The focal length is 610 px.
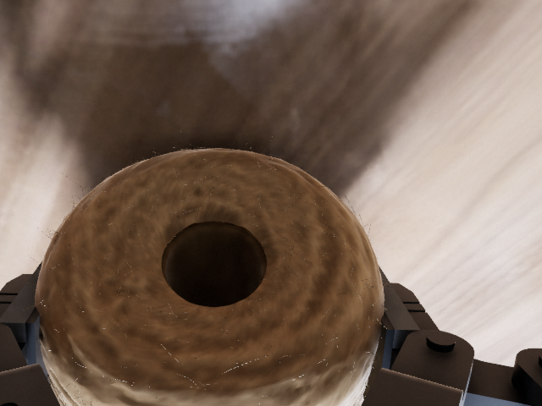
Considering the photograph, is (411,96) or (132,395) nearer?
(132,395)

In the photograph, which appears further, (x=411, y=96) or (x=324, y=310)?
(x=411, y=96)

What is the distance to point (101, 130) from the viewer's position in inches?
5.80

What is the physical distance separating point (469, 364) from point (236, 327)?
41 millimetres

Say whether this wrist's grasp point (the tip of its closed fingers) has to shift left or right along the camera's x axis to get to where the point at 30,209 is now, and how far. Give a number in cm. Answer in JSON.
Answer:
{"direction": "left", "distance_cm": 5.3}

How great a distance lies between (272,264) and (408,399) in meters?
0.04

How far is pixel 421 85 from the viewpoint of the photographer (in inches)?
5.55

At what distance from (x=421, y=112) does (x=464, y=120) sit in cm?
1.2

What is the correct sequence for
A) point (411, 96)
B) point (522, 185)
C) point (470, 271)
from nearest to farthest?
1. point (411, 96)
2. point (522, 185)
3. point (470, 271)

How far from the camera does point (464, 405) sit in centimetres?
10.6

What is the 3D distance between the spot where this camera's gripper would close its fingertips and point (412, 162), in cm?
6.2

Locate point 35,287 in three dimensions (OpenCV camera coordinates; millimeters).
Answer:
(-49, 17, 125)

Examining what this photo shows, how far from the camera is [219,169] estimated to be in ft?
0.44

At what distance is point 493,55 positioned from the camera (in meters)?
0.14

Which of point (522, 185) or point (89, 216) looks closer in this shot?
point (89, 216)

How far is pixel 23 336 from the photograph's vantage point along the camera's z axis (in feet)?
0.37

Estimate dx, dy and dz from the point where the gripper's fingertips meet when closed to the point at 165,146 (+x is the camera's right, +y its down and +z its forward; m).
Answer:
(-0.012, -0.037, 0.001)

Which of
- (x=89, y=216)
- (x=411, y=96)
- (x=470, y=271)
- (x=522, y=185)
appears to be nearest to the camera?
(x=89, y=216)

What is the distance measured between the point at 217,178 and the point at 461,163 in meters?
0.07

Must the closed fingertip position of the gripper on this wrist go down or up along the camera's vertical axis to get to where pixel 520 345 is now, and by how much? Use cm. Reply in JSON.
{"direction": "down", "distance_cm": 3.4}

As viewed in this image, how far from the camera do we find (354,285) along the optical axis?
117 millimetres

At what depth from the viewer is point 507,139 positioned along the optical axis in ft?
0.51

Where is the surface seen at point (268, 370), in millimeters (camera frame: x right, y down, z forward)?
(-1, 29, 105)

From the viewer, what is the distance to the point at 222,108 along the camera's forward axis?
5.66 inches

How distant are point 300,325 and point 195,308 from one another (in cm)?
1.9

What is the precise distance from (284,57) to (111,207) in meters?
0.05

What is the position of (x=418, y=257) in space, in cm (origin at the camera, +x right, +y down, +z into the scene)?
(4.7, 1.7, 19.4)
